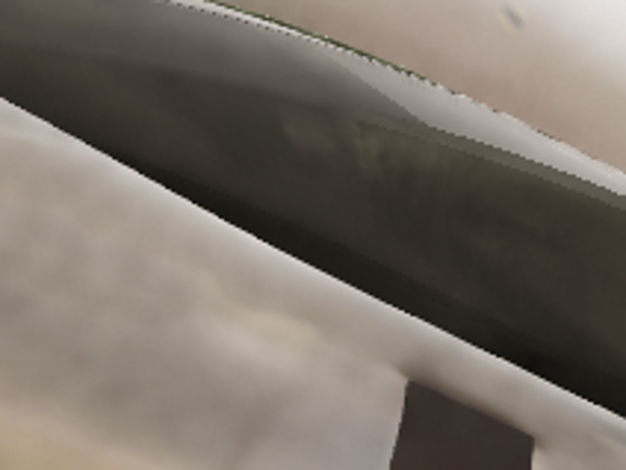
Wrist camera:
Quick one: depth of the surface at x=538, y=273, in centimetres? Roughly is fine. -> 20
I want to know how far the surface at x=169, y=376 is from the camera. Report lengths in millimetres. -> 133
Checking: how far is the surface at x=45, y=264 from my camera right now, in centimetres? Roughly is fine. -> 14
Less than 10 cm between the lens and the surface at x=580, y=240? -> nope
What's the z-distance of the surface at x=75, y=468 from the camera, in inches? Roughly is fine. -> 5
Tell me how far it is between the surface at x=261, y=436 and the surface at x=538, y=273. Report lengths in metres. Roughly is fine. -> 0.08
